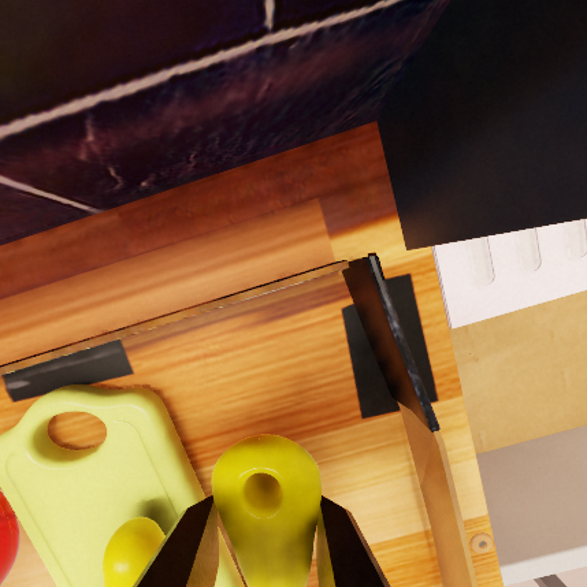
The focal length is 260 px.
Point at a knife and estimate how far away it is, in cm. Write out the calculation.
Position in the image: (267, 530)
Edges: (228, 537), (314, 537)
Span in the image = 314 - 228 = 86 px
Physical span ≈ 2.4 cm
Depth = focal length * physical span / span in the image = 260 * 2.4 / 86 = 7.3 cm
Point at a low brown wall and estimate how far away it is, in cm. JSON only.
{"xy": [115, 335], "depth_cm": 8.9}
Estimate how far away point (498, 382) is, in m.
0.220
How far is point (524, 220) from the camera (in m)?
0.053
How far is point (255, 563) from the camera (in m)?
0.071
